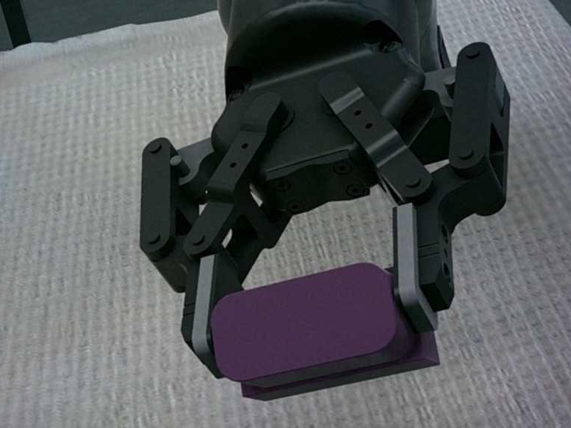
### Please report the distance between the lens and the purple brick seen at column 285, row 343. Answer in cm. Reply in plain English.
Somewhere near 37.6 centimetres.

### How far is it from the purple brick seen at column 285, row 343 over to the spot at pixel column 410, row 90? Answer in cm. Reply in plain English.
Estimated: 10.8 centimetres.

### Which one is closer to the lens, the spot at pixel column 90, row 54 or the spot at pixel column 410, row 90, in this image? Reply in plain English.
Going with the spot at pixel column 410, row 90.

